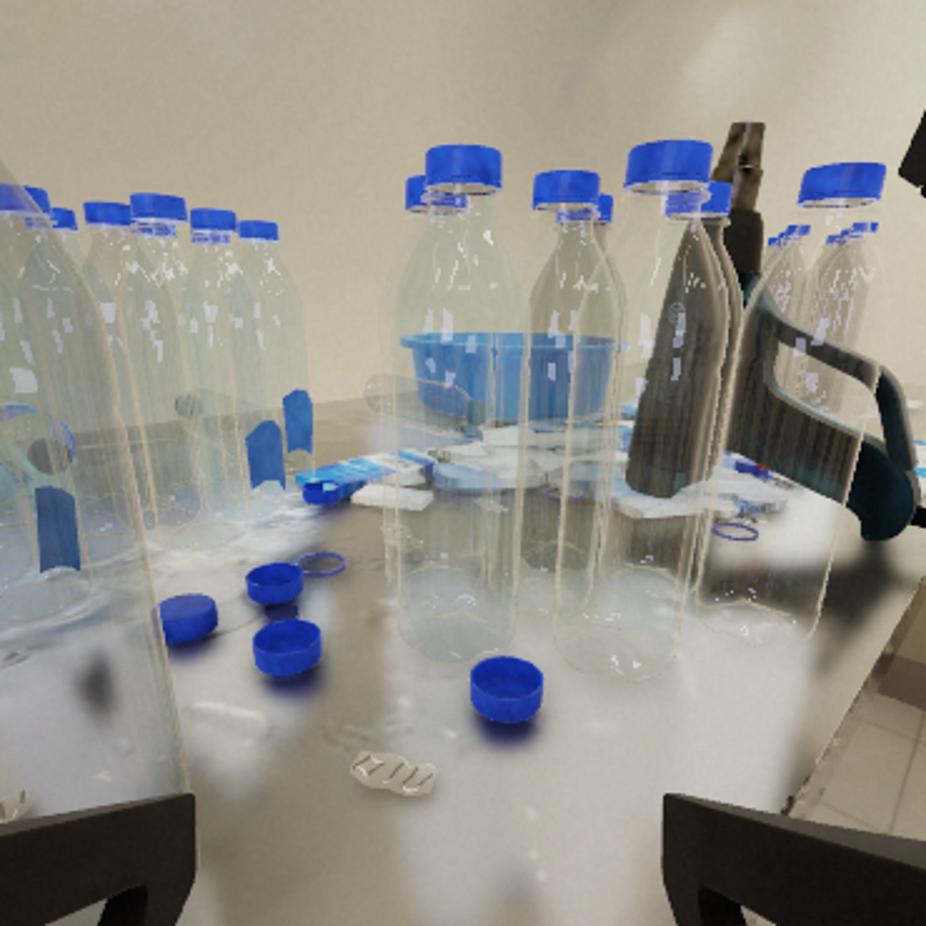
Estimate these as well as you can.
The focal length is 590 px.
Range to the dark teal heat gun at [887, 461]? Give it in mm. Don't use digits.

three hundred eighty millimetres

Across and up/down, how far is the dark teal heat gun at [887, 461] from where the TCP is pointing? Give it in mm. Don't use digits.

right by two hundred seventy-eight millimetres, up by seventy-seven millimetres

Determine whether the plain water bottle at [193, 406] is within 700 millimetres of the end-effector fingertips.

yes

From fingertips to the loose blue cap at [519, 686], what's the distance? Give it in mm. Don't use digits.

one hundred fifty-four millimetres

